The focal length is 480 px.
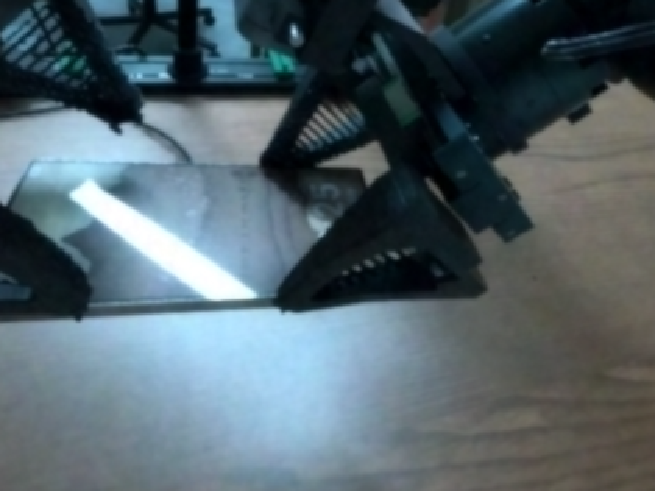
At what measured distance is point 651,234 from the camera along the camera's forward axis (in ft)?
1.645

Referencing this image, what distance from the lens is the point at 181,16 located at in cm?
48.0

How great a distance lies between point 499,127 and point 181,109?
1.438 feet

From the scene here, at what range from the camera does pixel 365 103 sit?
173 millimetres

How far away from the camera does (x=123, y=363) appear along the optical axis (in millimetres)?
351

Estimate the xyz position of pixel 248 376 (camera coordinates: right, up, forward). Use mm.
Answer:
(-49, -72, 357)

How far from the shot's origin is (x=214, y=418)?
1.114 feet

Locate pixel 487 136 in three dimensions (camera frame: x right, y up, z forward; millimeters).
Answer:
(61, 44, 170)

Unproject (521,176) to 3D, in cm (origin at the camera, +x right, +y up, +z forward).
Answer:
(22.7, 9.1, 53.2)

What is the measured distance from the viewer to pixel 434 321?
0.401 metres

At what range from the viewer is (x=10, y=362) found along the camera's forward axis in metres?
0.343

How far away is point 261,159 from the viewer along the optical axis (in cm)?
24.5

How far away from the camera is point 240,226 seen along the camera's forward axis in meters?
0.223
